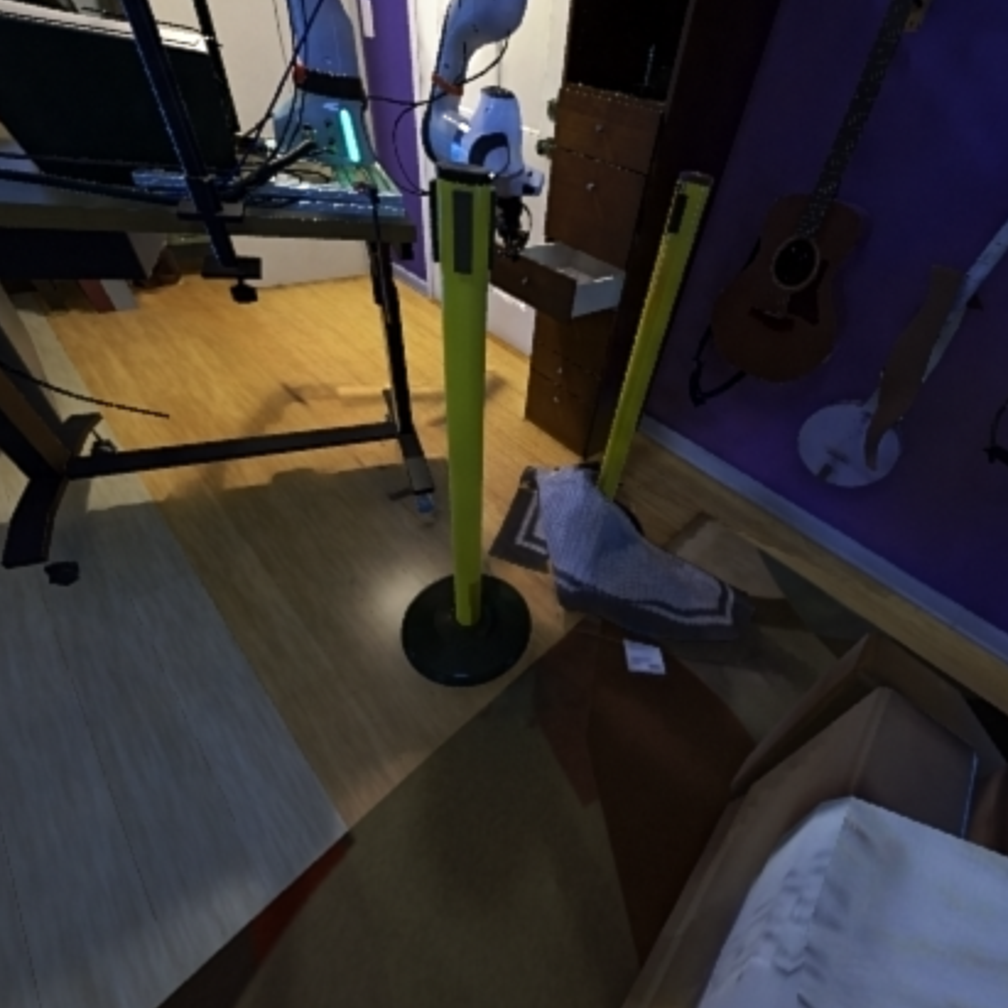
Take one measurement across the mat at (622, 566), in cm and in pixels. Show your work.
Physical size ≈ 85.5 cm
Edge pixels: (517, 489), (724, 642)
Size in the image = sqrt((724 - 517)^2 + (642 - 489)^2) = 257 px
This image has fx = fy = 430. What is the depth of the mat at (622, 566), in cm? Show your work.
Depth = focal length * physical size / size in the image = 430 * 85.5 / 257 = 143.1 cm
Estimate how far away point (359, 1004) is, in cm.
71.0
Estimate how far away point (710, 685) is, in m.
1.189
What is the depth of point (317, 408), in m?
1.790
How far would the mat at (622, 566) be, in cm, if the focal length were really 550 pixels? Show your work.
Depth = focal length * physical size / size in the image = 550 * 85.5 / 257 = 183.0 cm
